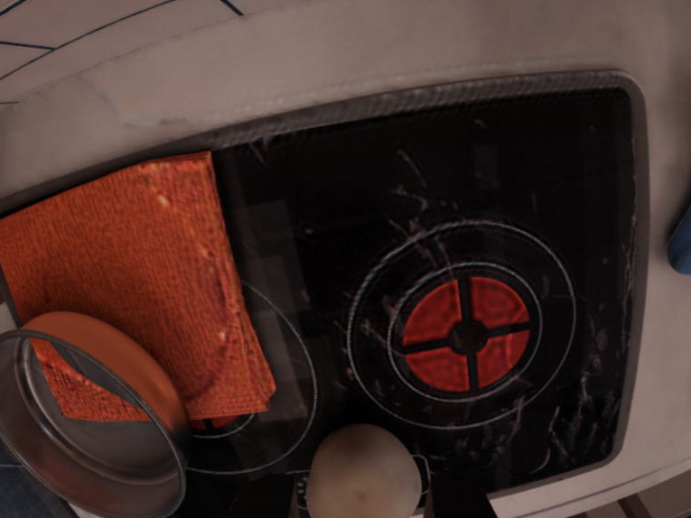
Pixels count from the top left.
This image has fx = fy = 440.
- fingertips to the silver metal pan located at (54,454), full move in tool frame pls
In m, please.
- Move the gripper 0.150 m left, 0.061 m down and 0.046 m forward.
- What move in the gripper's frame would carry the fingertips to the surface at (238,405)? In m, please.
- Measured from the fingertips in the tool frame, the surface at (238,405) lies 0.049 m left, 0.027 m down and 0.061 m forward.
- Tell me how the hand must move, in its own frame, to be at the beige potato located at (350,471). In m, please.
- The fingertips will meet the beige potato located at (350,471) after a gripper-frame move of 0.005 m left, 0.038 m down and 0.040 m forward.
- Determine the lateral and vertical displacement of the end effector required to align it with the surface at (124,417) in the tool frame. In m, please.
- To center the surface at (124,417) on the tool axis, the gripper moves 0.104 m left and 0.038 m down.
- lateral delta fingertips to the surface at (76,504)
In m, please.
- I'd say 0.134 m left.
